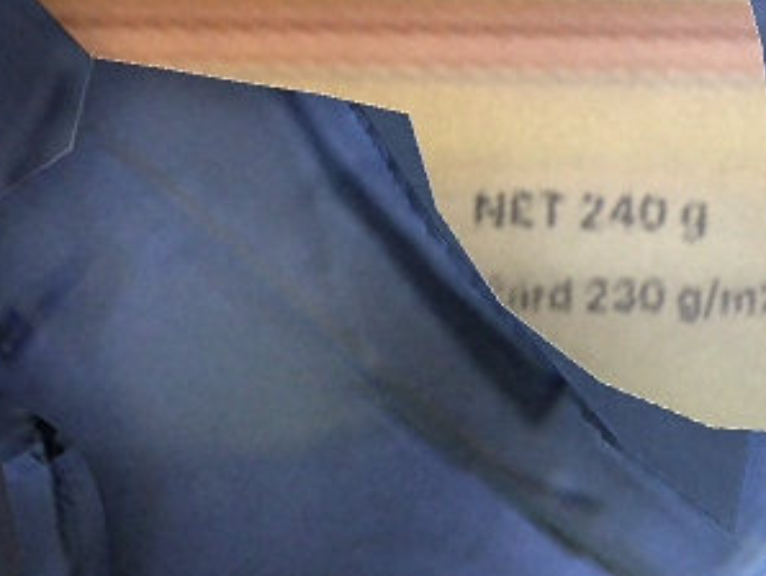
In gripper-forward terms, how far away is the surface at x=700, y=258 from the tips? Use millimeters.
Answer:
87 mm ahead.
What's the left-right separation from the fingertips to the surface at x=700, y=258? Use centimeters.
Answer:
Looks like 3.4 cm right.
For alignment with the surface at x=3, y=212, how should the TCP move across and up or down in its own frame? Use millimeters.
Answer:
It's 88 mm left and 23 mm down.
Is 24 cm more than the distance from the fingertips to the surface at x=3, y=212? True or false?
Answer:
true
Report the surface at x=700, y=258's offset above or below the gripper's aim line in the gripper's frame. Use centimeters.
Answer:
Move the gripper 2.8 cm down.
